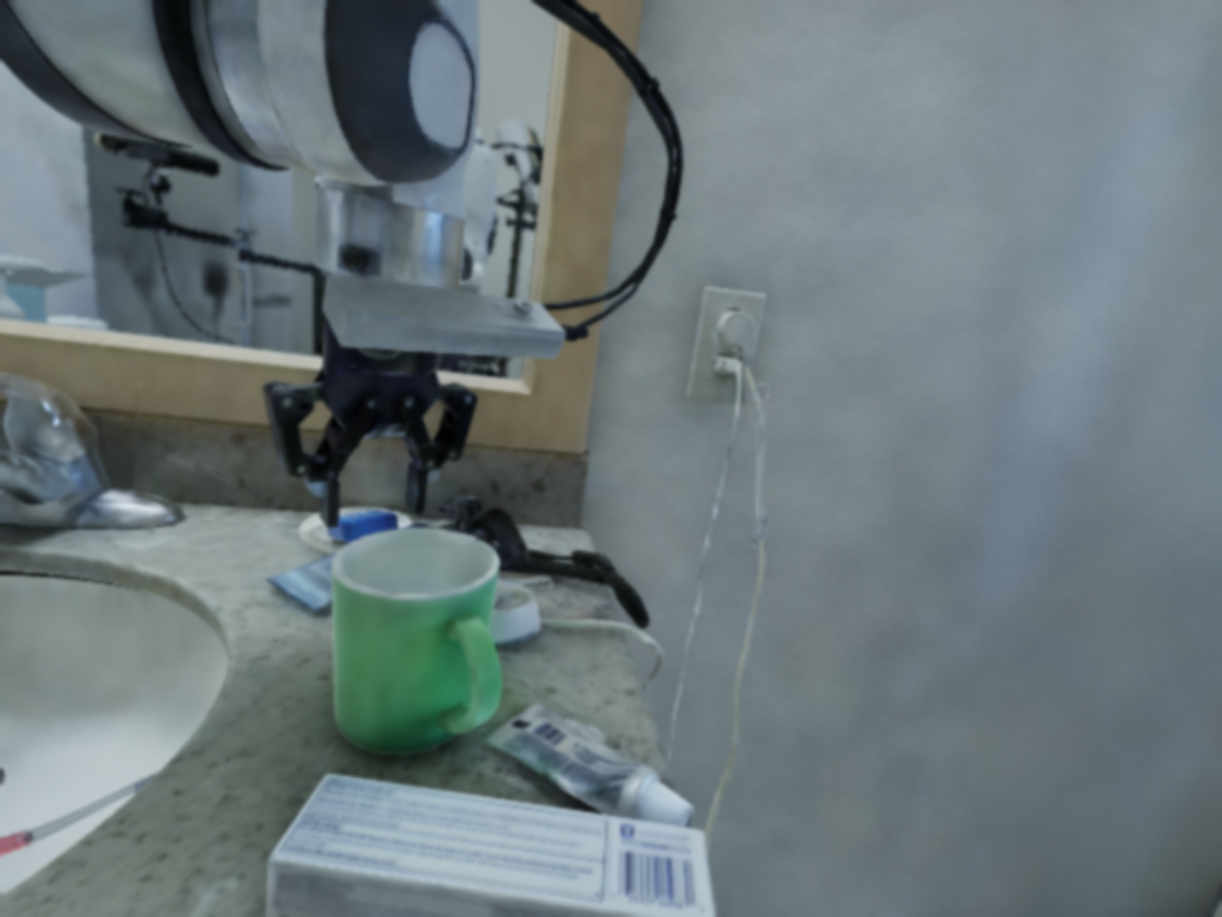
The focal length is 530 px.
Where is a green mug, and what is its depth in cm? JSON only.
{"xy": [443, 654], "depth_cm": 23.8}
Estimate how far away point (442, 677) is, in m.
0.241
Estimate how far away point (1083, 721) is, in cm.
79.8
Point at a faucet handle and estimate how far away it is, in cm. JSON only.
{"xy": [29, 428], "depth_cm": 38.3}
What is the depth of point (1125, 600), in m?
0.749
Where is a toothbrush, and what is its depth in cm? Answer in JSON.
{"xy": [42, 831], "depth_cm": 28.7}
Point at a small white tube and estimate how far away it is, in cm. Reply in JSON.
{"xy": [531, 740], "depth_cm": 25.8}
